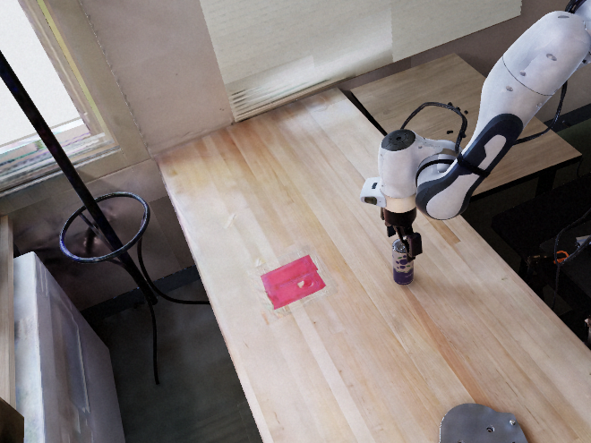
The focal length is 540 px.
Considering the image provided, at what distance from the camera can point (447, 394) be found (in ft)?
3.985

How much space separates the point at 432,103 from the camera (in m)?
1.216

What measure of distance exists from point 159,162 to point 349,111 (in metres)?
0.719

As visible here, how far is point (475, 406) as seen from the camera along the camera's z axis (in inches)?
45.88

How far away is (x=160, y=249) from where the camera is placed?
232.0cm

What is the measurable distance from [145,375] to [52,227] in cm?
70.3

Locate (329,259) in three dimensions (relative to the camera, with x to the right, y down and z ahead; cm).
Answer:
(9.7, 10.6, 153.1)

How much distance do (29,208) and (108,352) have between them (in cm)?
71.7

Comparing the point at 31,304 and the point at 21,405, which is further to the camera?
the point at 31,304

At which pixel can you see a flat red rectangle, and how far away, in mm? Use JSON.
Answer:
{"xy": [284, 285], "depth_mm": 1491}

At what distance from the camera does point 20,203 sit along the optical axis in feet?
6.278

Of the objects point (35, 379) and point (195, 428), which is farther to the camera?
point (195, 428)

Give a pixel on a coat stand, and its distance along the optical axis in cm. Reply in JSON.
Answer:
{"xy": [13, 84], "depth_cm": 140.4}

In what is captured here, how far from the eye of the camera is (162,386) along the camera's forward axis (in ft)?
7.122

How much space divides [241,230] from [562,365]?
36.54 inches

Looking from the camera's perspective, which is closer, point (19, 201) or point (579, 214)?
point (579, 214)

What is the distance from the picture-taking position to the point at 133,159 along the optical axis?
197.5 centimetres

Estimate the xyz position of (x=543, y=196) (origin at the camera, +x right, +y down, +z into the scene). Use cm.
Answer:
(69.2, -7.0, 153.1)

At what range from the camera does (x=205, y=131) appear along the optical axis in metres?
2.026
